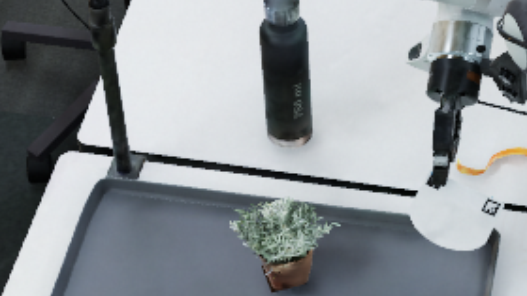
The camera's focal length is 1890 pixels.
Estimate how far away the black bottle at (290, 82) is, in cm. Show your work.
True size ≈ 6.9 cm
Edge pixels: (263, 84), (310, 82)
Size in the image = sqrt((310 - 263)^2 + (84 - 82)^2) = 47 px
Distance = focal length * true size / size in the image = 1890 * 6.9 / 47 = 277.5 cm
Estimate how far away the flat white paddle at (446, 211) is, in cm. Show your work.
True size ≈ 11.8 cm
Edge pixels: (415, 196), (490, 233)
Size in the image = sqrt((490 - 415)^2 + (233 - 196)^2) = 84 px
Distance = focal length * true size / size in the image = 1890 * 11.8 / 84 = 265.5 cm
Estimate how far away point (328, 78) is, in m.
2.978
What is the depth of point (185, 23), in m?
3.063
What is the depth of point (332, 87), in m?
2.965
